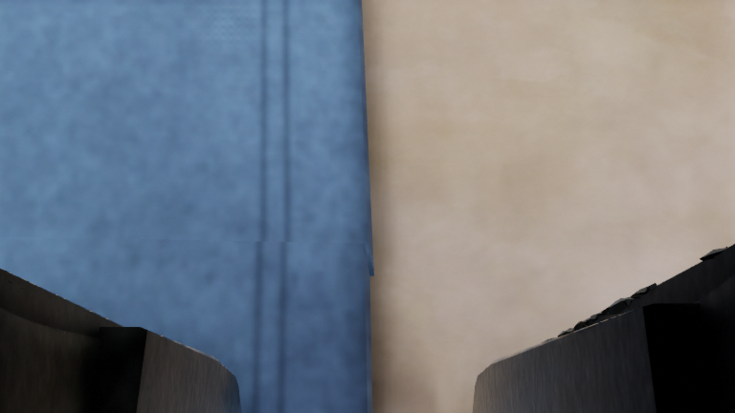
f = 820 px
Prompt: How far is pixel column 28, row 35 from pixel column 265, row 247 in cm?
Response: 5.7 centimetres

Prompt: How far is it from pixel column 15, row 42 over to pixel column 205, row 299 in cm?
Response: 5.8 centimetres

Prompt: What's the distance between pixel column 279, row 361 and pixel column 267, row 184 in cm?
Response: 3.1 centimetres

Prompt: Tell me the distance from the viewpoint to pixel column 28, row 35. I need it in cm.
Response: 14.5 centimetres

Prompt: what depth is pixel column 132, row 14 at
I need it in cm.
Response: 15.0 centimetres

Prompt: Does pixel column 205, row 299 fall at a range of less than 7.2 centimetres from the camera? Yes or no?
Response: no

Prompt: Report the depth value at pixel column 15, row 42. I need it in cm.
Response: 14.4 centimetres

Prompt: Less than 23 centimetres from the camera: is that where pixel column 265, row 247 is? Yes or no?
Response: yes

